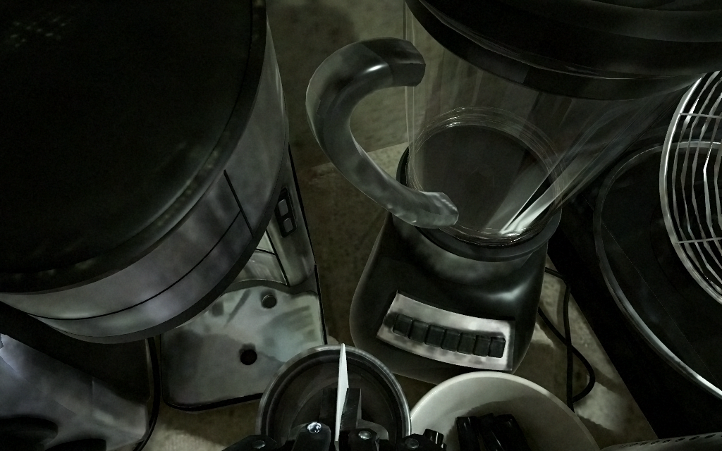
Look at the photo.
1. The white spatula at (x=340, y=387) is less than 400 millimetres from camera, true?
Yes
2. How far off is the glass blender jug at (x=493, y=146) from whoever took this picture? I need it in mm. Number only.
208
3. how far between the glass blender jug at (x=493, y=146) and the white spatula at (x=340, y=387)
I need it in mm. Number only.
131
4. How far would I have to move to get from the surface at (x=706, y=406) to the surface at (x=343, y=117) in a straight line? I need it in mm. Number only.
386
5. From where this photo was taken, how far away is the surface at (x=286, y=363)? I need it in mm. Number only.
237
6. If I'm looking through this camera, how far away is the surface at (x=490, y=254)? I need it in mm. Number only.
305
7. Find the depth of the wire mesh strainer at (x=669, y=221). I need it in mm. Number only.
203
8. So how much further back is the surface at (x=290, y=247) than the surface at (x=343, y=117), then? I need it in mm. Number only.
194
